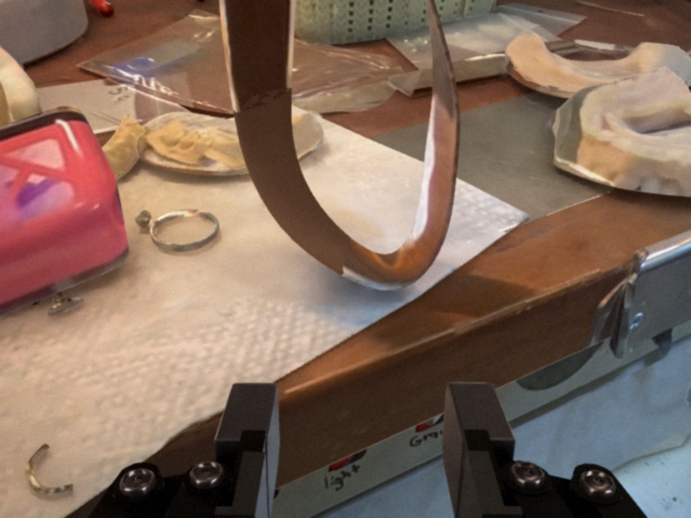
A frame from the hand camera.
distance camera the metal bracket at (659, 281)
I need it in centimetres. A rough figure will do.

23

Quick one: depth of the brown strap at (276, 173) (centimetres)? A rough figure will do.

20

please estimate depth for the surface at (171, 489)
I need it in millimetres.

105

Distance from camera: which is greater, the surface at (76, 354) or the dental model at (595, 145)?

dental model at (595, 145)

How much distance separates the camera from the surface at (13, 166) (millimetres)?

194

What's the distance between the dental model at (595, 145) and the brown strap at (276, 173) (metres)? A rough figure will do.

0.12

